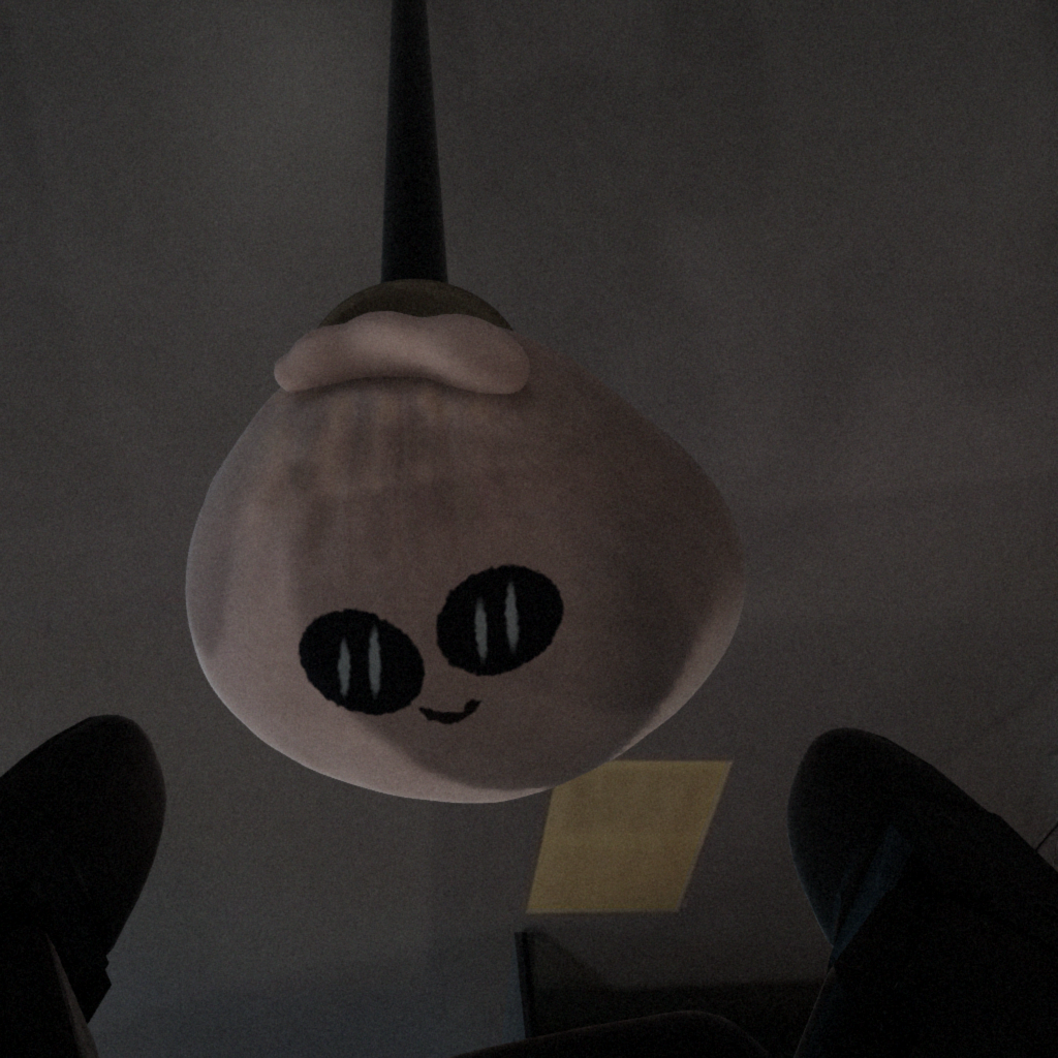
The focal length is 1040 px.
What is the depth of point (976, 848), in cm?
11.5
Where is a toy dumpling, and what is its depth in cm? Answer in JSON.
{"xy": [472, 640], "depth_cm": 14.6}
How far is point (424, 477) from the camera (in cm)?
14.6
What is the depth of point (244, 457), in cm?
16.0
